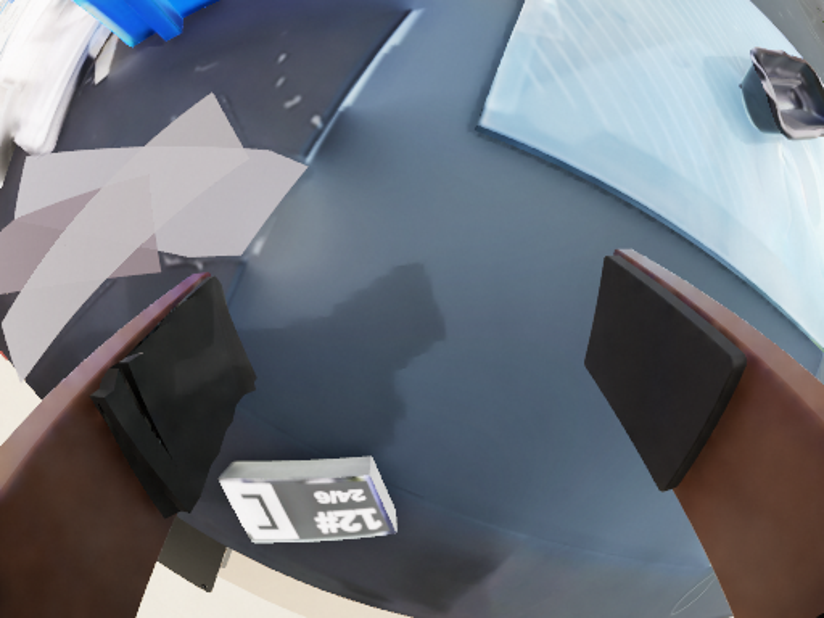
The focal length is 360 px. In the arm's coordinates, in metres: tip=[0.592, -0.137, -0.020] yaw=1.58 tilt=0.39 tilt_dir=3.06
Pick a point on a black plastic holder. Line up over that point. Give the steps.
Black plastic holder: pixel (755, 110)
Spot straight below the gripper: (409, 304)
Gap right in the picture ≈ 0.180 m
Gap up in the picture ≈ 0.090 m
Picture right, in the arm's axes = (cos(yaw), sin(yaw)) = (cos(1.58), sin(1.58)) = (-0.009, 1.000)
Picture up, in the arm's axes = (-sin(yaw), cos(yaw)) = (-1.000, -0.009)
Move = gap right × picture right + gap up × picture up = 0.180 × (-0.009, 1.000) + 0.090 × (-1.000, -0.009) = (-0.092, 0.179) m
Goal = tip + move = (0.592, -0.137) + (-0.092, 0.179) = (0.500, 0.042) m
Distance to move = √((-0.092)² + 0.179²) = 0.201 m
Lined up already (within 0.02 m)? 0.201 ≥ 0.02, so no
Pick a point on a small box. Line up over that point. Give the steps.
Small box: pixel (330, 485)
Spot straight below the gripper: (409, 304)
Gap right in the picture ≈ -0.031 m
Gap up in the picture ≈ -0.059 m
Picture right, in the arm's axes = (cos(yaw), sin(yaw)) = (cos(1.58), sin(1.58)) = (-0.009, 1.000)
Picture up, in the arm's axes = (-sin(yaw), cos(yaw)) = (-1.000, -0.009)
Move = gap right × picture right + gap up × picture up = -0.031 × (-0.009, 1.000) + (-0.059) × (-1.000, -0.009) = (0.059, -0.030) m
Goal = tip + move = (0.592, -0.137) + (0.059, -0.030) = (0.651, -0.167) m
Distance to move = √(0.059² + (-0.030)²) = 0.066 m
Lined up already (within 0.02 m)? 0.066 ≥ 0.02, so no
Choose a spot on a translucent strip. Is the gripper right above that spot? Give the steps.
Translucent strip: pixel (267, 182)
Spot straight below the gripper: (409, 304)
Gap right in the picture ≈ -0.048 m
Gap up in the picture ≈ 0.045 m
Picture right, in the arm's axes = (cos(yaw), sin(yaw)) = (cos(1.58), sin(1.58)) = (-0.009, 1.000)
Picture up, in the arm's axes = (-sin(yaw), cos(yaw)) = (-1.000, -0.009)
Move = gap right × picture right + gap up × picture up = -0.048 × (-0.009, 1.000) + 0.045 × (-1.000, -0.009) = (-0.045, -0.048) m
Goal = tip + move = (0.592, -0.137) + (-0.045, -0.048) = (0.547, -0.185) m
Distance to move = √((-0.045)² + (-0.048)²) = 0.066 m
Lined up (within 0.02 m)? 0.066 ≥ 0.02, so no
